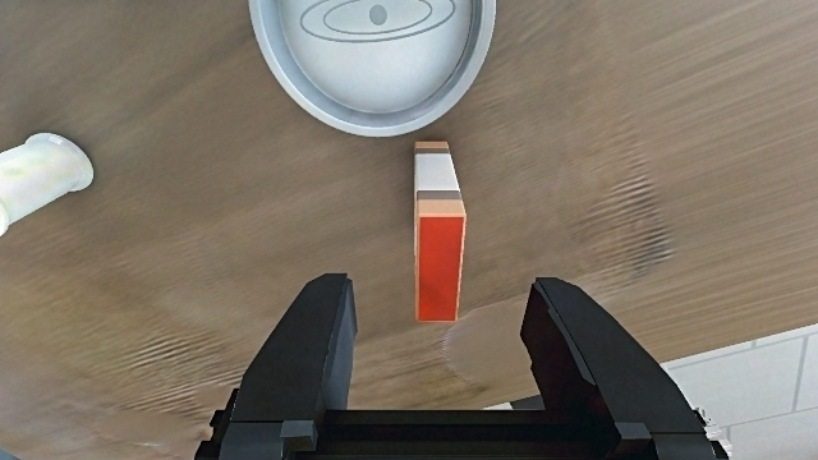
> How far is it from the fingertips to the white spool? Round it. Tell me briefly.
It's 0.18 m.
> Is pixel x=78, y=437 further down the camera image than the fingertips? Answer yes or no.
Yes.
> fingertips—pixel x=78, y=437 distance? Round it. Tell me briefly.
Something like 0.39 m.
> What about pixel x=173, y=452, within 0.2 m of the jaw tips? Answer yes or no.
No.
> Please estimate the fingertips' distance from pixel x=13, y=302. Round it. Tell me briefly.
That's about 0.29 m.
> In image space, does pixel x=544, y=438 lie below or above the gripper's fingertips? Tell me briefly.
Pixel x=544, y=438 appears below the gripper's fingertips in the frame.
